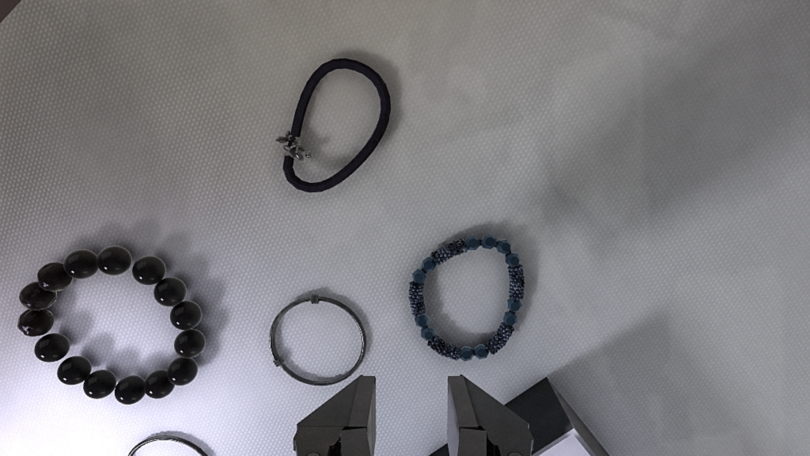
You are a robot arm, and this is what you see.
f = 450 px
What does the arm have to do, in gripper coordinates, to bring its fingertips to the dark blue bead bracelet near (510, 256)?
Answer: Right 49 mm / up 53 mm / forward 49 mm.
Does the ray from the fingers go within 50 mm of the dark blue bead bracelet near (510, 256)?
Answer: No.
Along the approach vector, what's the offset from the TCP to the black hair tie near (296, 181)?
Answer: 43 mm.
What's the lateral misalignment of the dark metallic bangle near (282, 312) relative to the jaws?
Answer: Left 66 mm.
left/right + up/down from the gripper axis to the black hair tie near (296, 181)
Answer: Left 53 mm / up 89 mm.
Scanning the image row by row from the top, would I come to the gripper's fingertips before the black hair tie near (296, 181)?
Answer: No.
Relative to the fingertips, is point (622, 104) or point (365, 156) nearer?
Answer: Point (365, 156).
